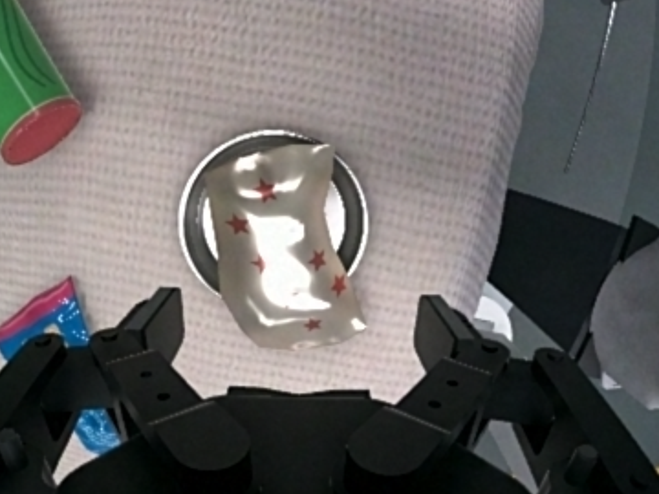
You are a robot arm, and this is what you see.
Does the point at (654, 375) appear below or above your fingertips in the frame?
Below.
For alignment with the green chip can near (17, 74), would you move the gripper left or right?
left
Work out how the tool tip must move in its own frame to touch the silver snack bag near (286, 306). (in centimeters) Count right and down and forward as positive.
(-1.0, 5.3, 12.3)
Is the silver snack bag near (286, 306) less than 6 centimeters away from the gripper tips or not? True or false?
False.
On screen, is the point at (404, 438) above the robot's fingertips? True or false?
False.
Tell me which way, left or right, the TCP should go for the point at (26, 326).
left
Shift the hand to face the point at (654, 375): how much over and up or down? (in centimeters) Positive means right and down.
(30.3, 10.5)
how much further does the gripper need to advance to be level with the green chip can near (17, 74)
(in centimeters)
11.0
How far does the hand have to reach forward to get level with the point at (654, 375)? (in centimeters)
7.6
